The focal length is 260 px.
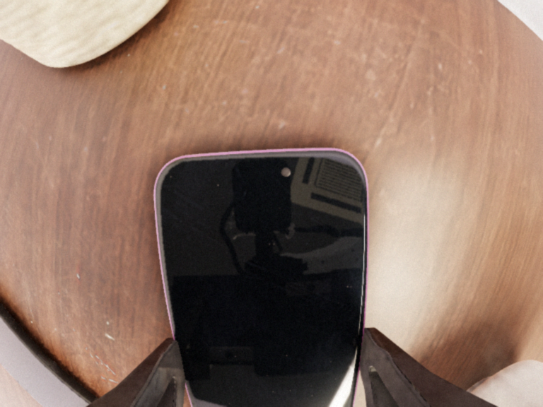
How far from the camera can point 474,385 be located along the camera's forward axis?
0.108 meters

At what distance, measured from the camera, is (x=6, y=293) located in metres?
0.103

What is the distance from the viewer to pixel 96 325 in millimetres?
104

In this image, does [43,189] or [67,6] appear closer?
[67,6]

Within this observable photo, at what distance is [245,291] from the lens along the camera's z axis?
8.4 centimetres

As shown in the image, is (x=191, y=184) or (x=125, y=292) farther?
(x=125, y=292)

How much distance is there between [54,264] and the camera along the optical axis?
10.0 cm

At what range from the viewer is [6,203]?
0.318 feet

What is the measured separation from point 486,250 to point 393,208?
0.063 m

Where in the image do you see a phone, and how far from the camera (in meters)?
(230,309), 0.084 meters

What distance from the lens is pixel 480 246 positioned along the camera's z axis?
0.329 ft

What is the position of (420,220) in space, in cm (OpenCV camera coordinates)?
(6.2, 0.7, 9.9)

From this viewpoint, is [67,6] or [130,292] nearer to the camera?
[67,6]

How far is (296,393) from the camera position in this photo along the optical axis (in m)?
0.087

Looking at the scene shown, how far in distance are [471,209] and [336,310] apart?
79 millimetres

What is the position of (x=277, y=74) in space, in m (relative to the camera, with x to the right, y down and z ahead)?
(0.002, -0.049, 0.092)

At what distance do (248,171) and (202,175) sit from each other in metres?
0.015

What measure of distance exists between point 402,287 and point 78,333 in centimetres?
16.5
